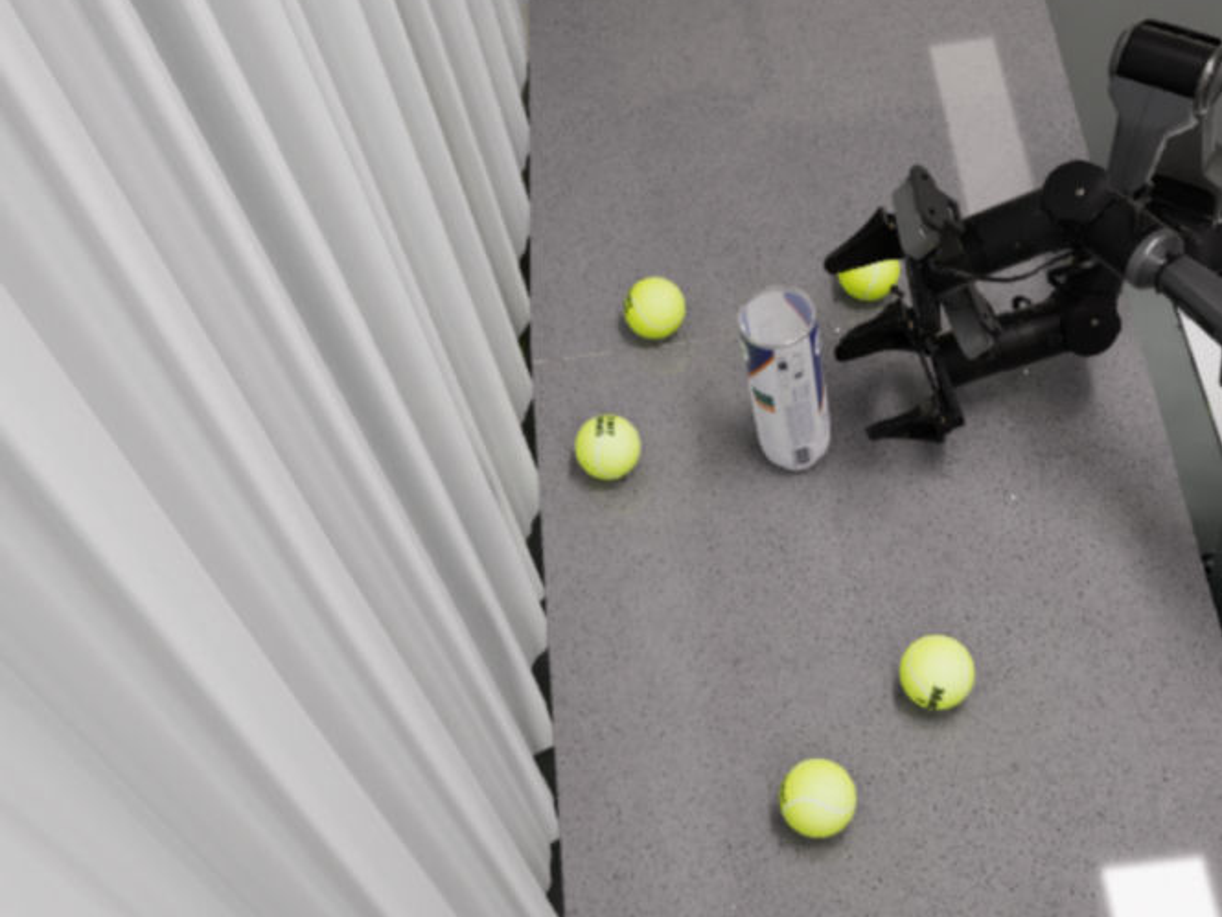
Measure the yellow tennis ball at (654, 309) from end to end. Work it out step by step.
Actual size ≈ 6.5 cm
Edge pixels: (654, 278), (654, 338)
Size in pixels = 338 - 278 = 60 px
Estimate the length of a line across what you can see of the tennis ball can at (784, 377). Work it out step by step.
Actual size ≈ 7.3 cm
Edge pixels: (749, 382), (824, 372)
Size in pixels = √((824 - 749)² + (382 - 372)²) = 76 px
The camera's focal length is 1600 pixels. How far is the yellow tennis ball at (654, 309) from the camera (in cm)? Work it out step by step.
Depth = focal length × actual size / size in pixels = 1600 × 6.5 / 60 = 173.3 cm
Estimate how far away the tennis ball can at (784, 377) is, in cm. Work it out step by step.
Depth = focal length × actual size / size in pixels = 1600 × 7.3 / 76 = 153.7 cm
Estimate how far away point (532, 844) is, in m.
1.385
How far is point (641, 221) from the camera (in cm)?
189.2
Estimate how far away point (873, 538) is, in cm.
158.7
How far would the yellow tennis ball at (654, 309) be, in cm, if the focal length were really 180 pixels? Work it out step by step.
Depth = focal length × actual size / size in pixels = 180 × 6.5 / 60 = 19.5 cm
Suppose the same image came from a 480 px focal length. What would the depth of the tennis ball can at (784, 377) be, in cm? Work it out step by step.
Depth = focal length × actual size / size in pixels = 480 × 7.3 / 76 = 46.1 cm
